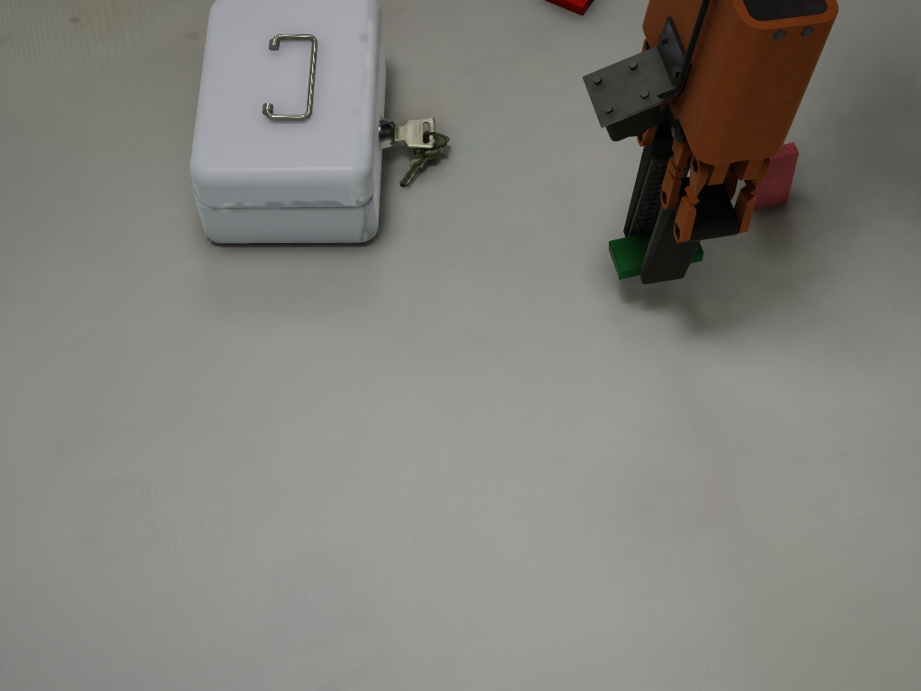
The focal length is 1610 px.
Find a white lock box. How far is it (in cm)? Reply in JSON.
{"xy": [308, 166], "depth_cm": 77.9}
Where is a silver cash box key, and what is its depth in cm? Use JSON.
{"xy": [416, 139], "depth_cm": 84.2}
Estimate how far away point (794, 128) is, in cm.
85.8
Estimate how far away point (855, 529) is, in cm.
74.0
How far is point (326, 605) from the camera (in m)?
0.730
